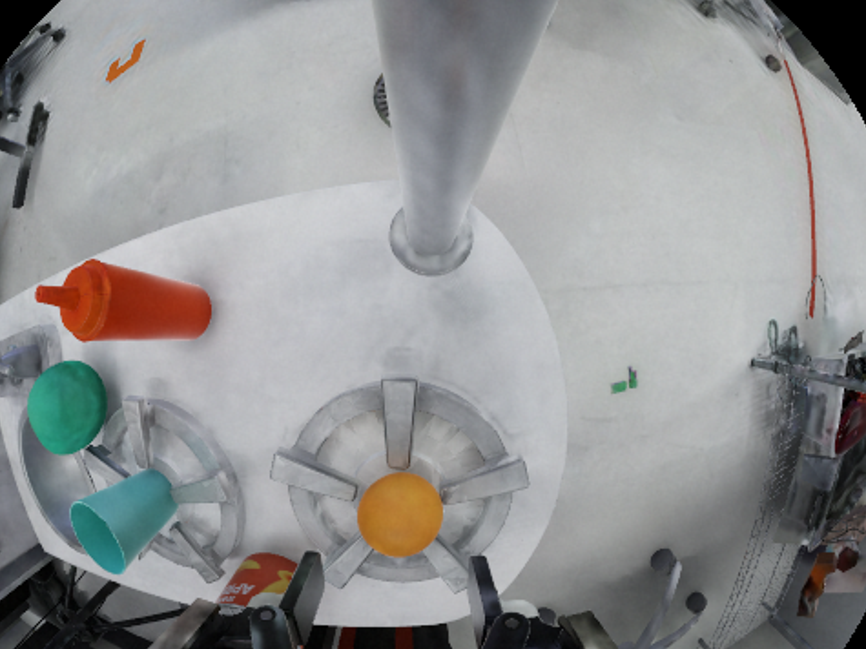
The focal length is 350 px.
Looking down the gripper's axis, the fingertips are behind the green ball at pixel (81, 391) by 0.030 m.
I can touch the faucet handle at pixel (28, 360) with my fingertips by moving 0.304 m to the left, 0.089 m up and 0.035 m forward.
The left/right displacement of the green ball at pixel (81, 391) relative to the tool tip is 0.211 m to the left.
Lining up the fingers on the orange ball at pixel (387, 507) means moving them 0.005 m to the left and 0.022 m up.
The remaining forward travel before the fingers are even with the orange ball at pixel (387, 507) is 0.016 m.
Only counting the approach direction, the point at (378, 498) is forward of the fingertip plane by 0.021 m.
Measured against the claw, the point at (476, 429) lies right.
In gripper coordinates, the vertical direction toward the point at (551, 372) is up.
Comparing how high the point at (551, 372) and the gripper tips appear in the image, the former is higher.
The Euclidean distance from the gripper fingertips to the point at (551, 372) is 0.131 m.
